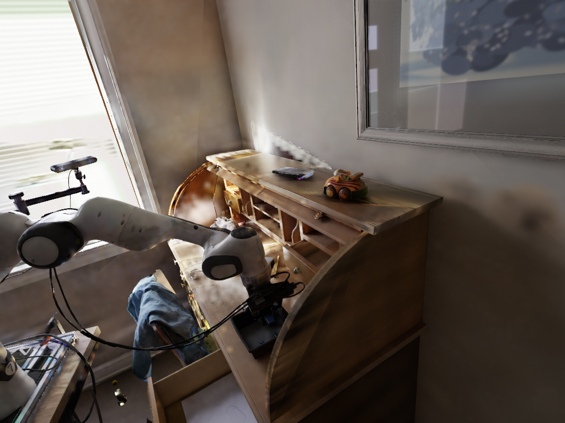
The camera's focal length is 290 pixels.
Which is closer to where the photo was taken from, the orange toy car seen at (356, 187) or the point at (138, 293)? Use a full sentence. In the depth comparison of the orange toy car seen at (356, 187) and the point at (138, 293), the closer one is the orange toy car seen at (356, 187).
Need to know the nearer one: the point at (64, 255) or the point at (204, 400). Use a full sentence. Of the point at (64, 255) and the point at (204, 400), nearest the camera position is the point at (64, 255).
Is the point at (200, 253) further away from the camera than the drawer seen at (170, 402)? Write 1 for yes and 0 for no. 1
What's the camera depth reading for the dark rectangular slab seen at (285, 173)? Use a full sentence. Relative to the camera, the dark rectangular slab seen at (285, 173) sits at a depth of 105.1 cm.
Which is closest to the camera between the point at (187, 324) and the point at (366, 382)? Use a full sentence. Checking the point at (187, 324) against the point at (366, 382), the one with less depth is the point at (366, 382).
From the viewpoint of this shot, is the point at (200, 235) under 200 cm away? Write 1 for yes and 0 for no. 1
Distance, the point at (64, 255) to the point at (200, 253)? Use a full sentence. Going straight from the point at (64, 255) to the point at (200, 253) covers 86.1 cm.
